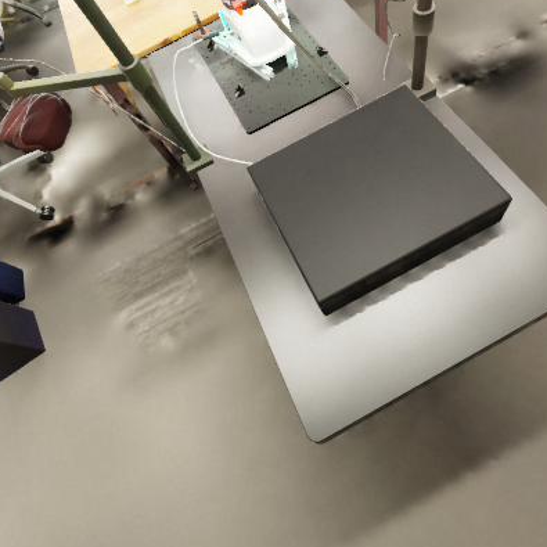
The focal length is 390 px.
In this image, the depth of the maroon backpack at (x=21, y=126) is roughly 222.2 cm.
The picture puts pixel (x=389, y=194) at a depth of 72.6 cm.
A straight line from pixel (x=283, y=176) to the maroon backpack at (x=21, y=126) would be 211.0 cm long.
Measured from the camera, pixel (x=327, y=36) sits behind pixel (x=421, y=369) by 33.1 cm.
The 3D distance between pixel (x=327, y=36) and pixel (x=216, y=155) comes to 48.7 cm.
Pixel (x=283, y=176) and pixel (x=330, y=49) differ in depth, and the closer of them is pixel (x=283, y=176).
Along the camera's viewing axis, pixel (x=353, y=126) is 79.9 cm out.
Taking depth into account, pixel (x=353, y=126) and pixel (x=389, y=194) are 18.5 cm apart.
